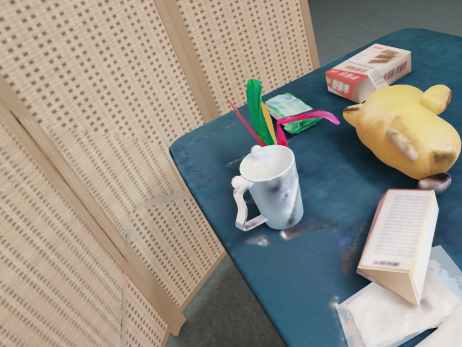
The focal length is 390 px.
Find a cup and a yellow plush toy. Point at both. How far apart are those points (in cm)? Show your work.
Cup: pixel (272, 180), depth ~ 51.5 cm
Yellow plush toy: pixel (416, 142), depth ~ 53.4 cm
Offset across the image ~ 20.5 cm
Depth offset = 53.4 - 51.5 = 1.9 cm
Total distance = sqrt(offset across the image**2 + depth offset**2) = sqrt(20.5**2 + 1.9**2) = 20.6 cm
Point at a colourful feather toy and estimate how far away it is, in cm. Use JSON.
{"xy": [269, 139], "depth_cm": 65.2}
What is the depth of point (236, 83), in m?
1.347
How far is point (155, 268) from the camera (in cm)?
124.7
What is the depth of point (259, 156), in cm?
56.7
